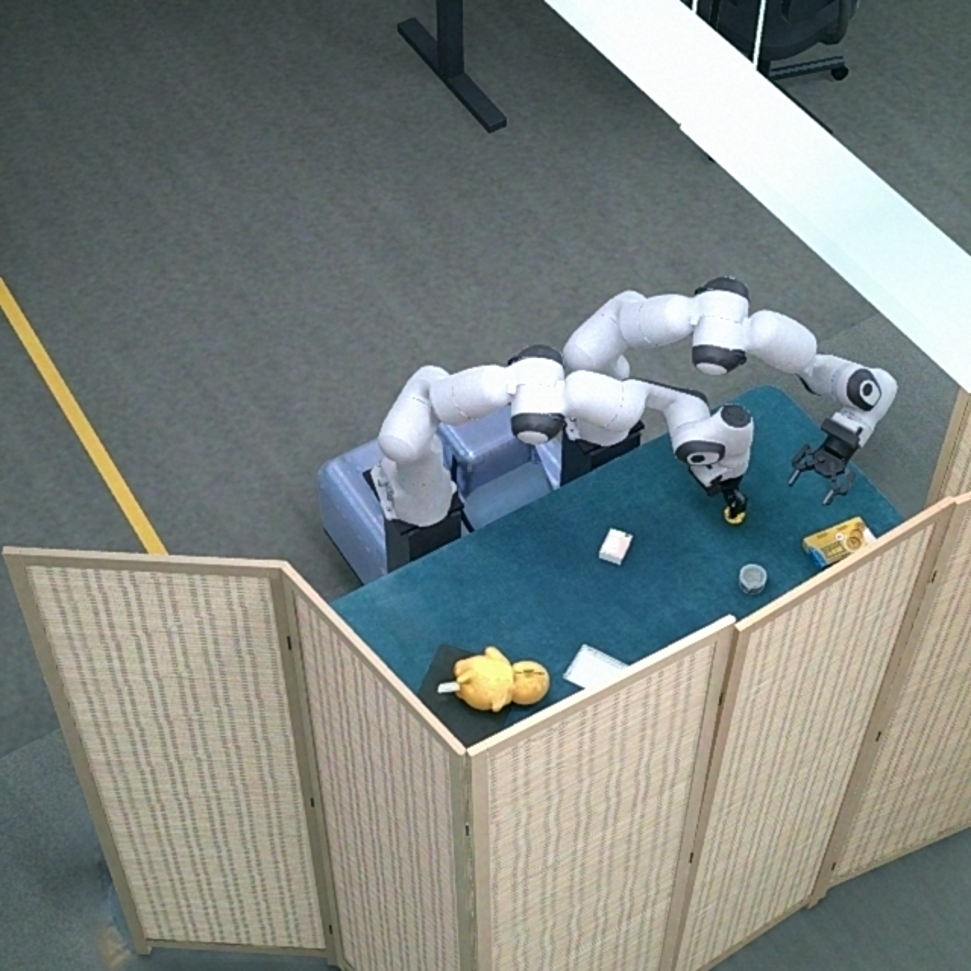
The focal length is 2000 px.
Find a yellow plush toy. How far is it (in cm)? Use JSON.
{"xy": [474, 680], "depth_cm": 436.8}
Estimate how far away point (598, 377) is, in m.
4.268
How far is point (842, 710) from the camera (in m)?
4.047
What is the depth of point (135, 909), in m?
4.685
